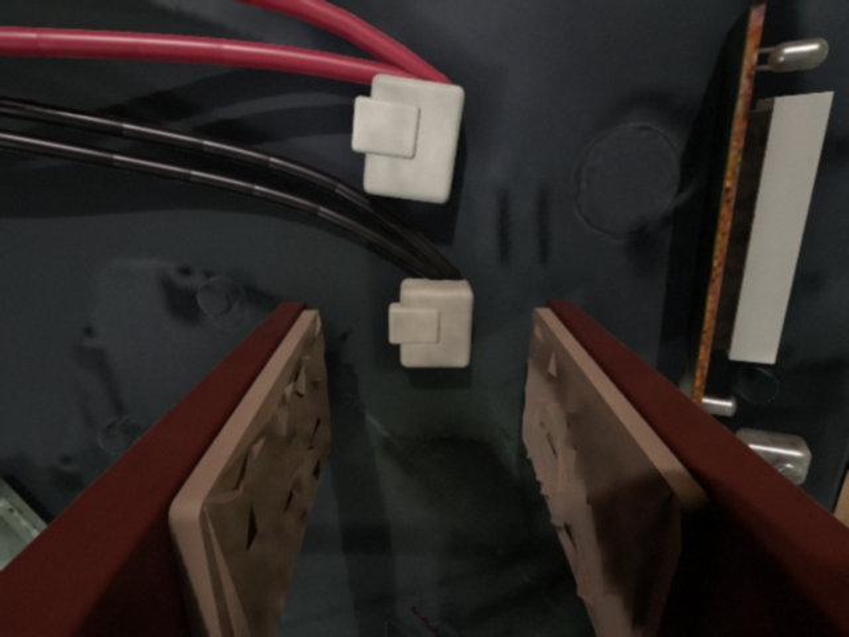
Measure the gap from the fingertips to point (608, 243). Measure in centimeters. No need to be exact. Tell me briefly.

Straight-line range from the fingertips to point (608, 243): 4cm.

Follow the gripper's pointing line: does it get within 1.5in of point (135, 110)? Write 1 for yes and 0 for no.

0

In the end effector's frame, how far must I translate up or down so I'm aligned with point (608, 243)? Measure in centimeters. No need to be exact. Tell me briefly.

Move 2cm up.

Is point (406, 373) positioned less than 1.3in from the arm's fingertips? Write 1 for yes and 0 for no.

1

